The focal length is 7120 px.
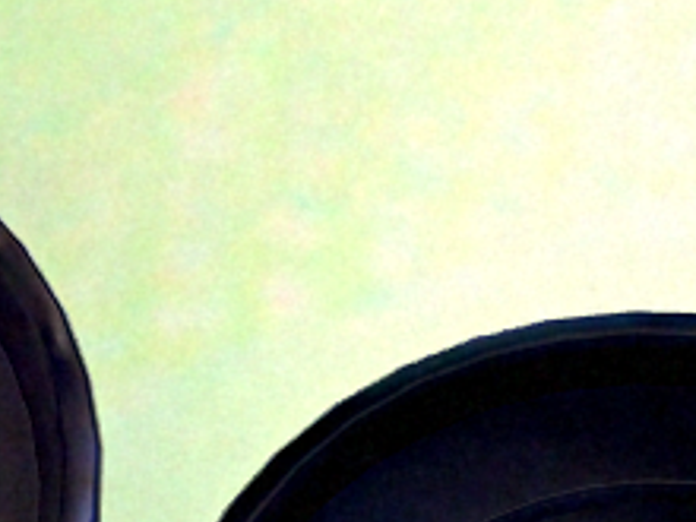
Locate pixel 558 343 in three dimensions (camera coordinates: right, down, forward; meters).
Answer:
(0.018, 0.007, 0.611)

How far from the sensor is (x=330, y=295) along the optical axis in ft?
2.48

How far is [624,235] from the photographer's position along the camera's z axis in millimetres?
763

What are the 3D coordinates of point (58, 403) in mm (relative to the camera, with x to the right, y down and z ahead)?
(-25, 12, 603)

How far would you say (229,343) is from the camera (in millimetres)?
751

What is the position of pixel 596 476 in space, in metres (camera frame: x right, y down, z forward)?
(0.021, 0.018, 0.610)

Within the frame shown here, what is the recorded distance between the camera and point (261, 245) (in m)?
0.76

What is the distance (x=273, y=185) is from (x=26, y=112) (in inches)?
1.10

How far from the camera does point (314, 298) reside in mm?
755

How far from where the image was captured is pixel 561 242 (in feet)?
2.50

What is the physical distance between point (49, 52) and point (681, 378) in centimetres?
17.1

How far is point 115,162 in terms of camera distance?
2.505 ft

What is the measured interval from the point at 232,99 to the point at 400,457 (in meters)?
0.17

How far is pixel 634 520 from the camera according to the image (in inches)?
24.11

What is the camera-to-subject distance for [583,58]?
77.7cm

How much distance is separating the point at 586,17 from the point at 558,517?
178mm
